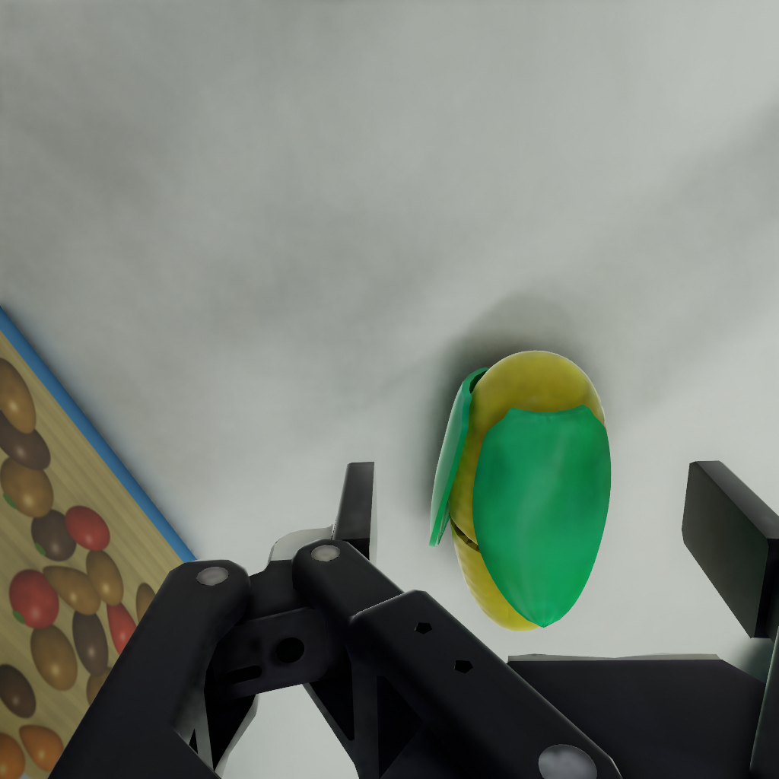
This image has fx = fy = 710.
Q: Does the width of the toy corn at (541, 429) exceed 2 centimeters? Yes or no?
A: yes
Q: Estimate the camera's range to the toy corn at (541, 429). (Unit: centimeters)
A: 15.6 centimeters
